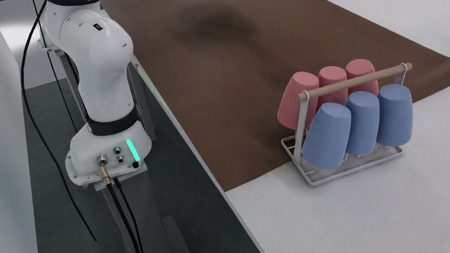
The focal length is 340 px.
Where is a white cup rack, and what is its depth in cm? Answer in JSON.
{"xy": [325, 90], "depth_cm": 61.7}
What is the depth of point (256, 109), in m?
0.873
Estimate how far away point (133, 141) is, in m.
0.850
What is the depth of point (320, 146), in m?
0.611
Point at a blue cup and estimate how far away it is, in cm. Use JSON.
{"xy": [320, 145], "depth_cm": 61.0}
